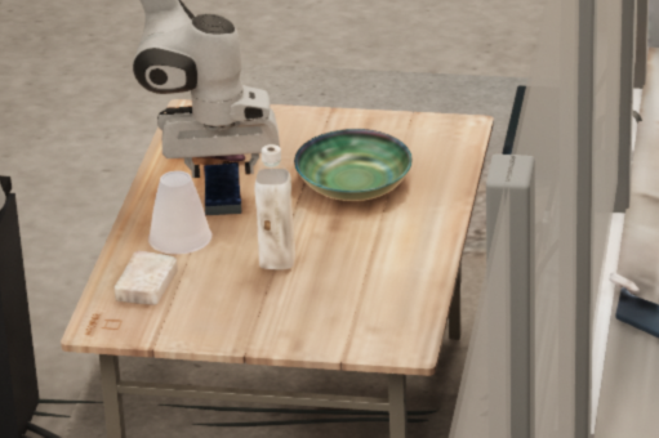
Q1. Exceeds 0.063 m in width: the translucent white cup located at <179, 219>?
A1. Yes

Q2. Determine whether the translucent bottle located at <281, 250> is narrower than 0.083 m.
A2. Yes

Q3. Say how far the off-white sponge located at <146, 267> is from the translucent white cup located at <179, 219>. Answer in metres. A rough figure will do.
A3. 0.1 m

